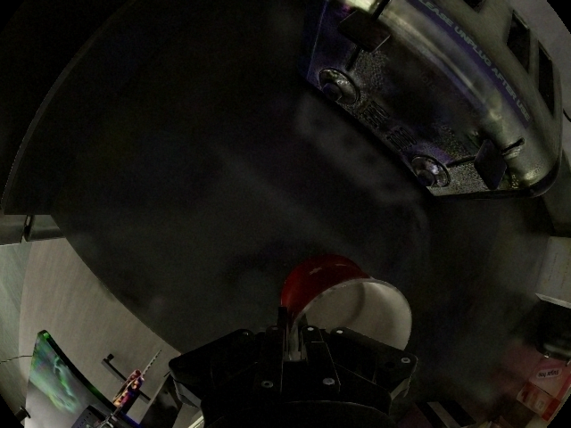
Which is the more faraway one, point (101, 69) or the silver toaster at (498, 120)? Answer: point (101, 69)
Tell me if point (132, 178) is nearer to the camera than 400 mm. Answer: yes
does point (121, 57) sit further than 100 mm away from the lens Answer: yes
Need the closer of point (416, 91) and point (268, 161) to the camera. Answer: point (416, 91)
